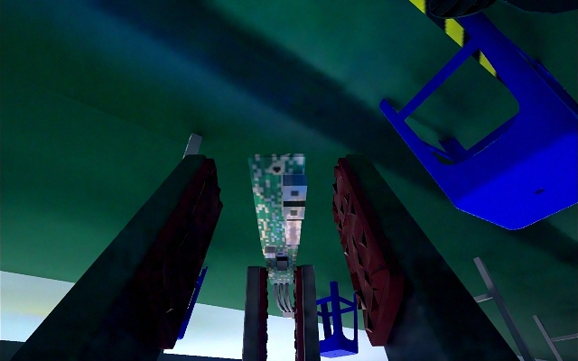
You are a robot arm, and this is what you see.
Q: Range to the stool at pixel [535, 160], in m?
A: 0.537 m
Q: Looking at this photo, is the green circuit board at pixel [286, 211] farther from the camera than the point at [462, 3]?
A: no
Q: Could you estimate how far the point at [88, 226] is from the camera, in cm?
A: 148.3 cm
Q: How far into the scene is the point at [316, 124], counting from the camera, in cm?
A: 101.5 cm
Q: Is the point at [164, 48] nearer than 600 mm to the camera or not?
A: no
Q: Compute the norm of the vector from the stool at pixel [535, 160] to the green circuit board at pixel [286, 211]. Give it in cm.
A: 66.5 cm
